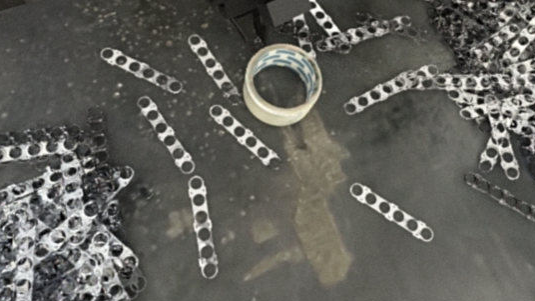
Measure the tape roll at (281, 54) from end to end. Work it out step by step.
Actual size ~ 10.3 cm
Edges: (256, 116), (305, 51)
Apparent size = sqrt((305 - 256)**2 + (116 - 51)**2) = 81 px
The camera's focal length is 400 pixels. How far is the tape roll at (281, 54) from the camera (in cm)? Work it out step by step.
Distance from the camera = focal length * actual size / apparent size = 400 * 10.3 / 81 = 50.9 cm
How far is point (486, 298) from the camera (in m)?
0.48
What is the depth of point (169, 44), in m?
0.53
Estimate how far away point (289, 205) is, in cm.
48.4
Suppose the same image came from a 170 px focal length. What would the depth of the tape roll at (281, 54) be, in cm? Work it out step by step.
Distance from the camera = focal length * actual size / apparent size = 170 * 10.3 / 81 = 21.6 cm
